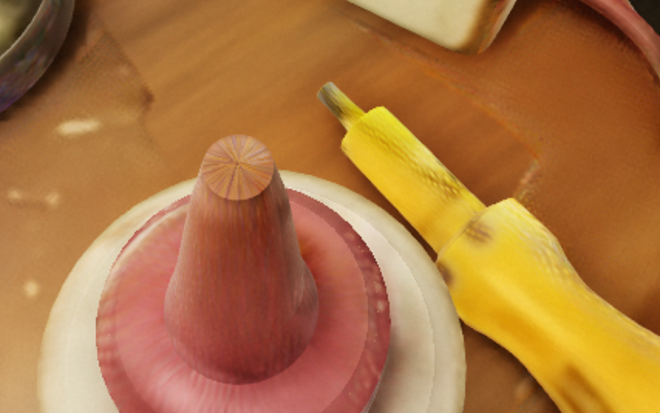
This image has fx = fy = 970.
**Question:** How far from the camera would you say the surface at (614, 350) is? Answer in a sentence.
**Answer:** The surface at (614, 350) lies at roughly 0.156 meters from the camera.

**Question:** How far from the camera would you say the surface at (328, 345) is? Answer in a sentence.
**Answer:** The surface at (328, 345) lies at roughly 0.076 meters from the camera.

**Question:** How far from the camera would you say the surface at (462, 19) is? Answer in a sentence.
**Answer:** The surface at (462, 19) lies at roughly 0.189 meters from the camera.

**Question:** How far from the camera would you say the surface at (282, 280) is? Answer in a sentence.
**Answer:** The surface at (282, 280) lies at roughly 0.060 meters from the camera.

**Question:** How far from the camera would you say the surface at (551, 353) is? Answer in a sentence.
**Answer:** The surface at (551, 353) lies at roughly 0.159 meters from the camera.

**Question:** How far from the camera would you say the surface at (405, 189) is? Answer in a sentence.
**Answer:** The surface at (405, 189) lies at roughly 0.172 meters from the camera.

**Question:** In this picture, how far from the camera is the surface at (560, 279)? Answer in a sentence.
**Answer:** From the viewpoint of this photo, the surface at (560, 279) is 0.161 meters away.

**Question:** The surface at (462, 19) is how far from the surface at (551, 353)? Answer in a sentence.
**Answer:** The vector from the surface at (551, 353) to the surface at (462, 19) has a length of 0.068 meters.

